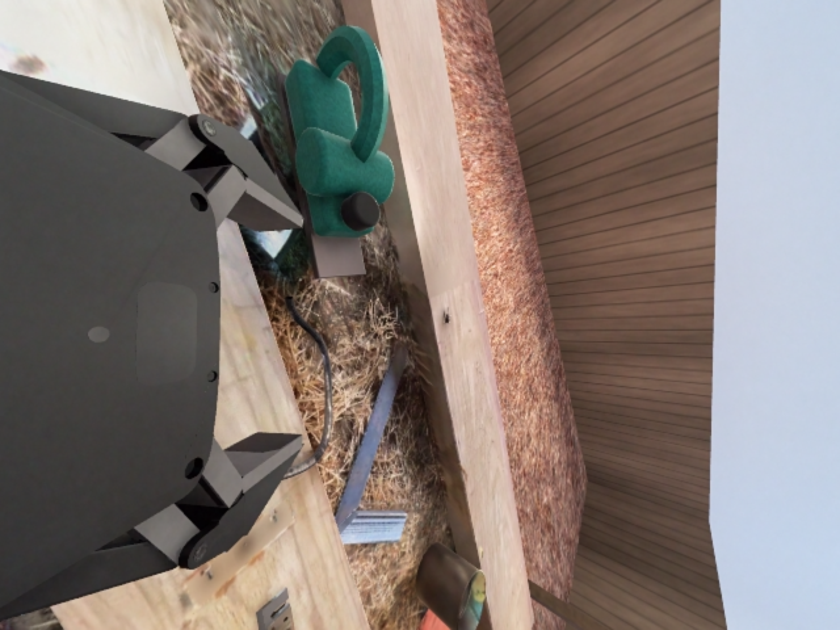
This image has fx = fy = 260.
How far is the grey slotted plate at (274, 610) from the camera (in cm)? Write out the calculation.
Actual size: about 3.3 cm
Edges: (256, 613), (291, 608)
Apparent size = sqrt((291 - 256)^2 + (613 - 608)^2) = 35 px
Depth = focal length * actual size / apparent size = 260 * 3.3 / 35 = 24.5 cm
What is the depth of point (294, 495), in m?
0.269
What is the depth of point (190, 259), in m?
0.065
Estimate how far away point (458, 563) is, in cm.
47.1
